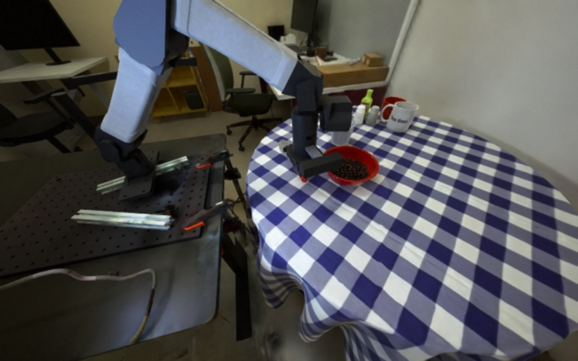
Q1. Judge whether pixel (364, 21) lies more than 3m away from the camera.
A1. no

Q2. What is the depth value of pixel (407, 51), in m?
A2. 1.02m

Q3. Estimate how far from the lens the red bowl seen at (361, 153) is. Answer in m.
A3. 0.55m

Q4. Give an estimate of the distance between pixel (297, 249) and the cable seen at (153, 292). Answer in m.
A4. 0.27m

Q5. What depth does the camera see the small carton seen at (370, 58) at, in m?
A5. 1.12m

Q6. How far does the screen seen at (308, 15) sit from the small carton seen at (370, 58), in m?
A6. 0.97m

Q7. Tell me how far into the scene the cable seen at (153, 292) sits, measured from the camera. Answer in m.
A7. 0.29m

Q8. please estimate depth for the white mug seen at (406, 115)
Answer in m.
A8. 0.66m

